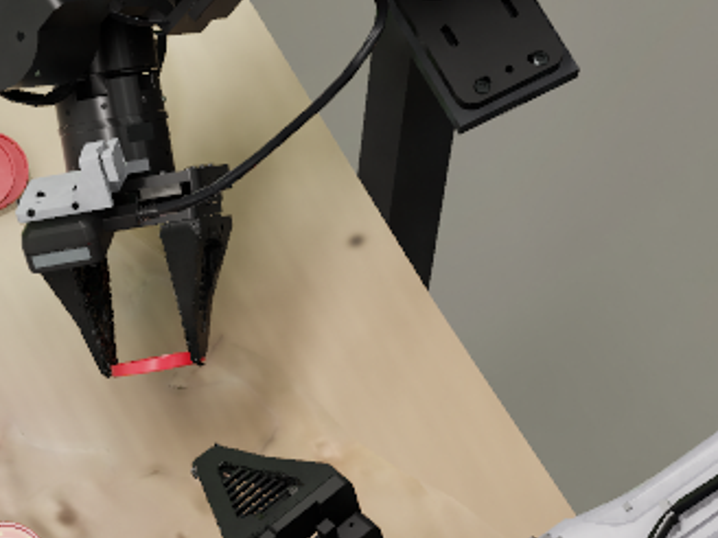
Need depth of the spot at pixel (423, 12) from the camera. 248 centimeters
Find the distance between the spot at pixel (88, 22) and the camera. 218 centimeters
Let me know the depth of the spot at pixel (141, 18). 223 centimeters
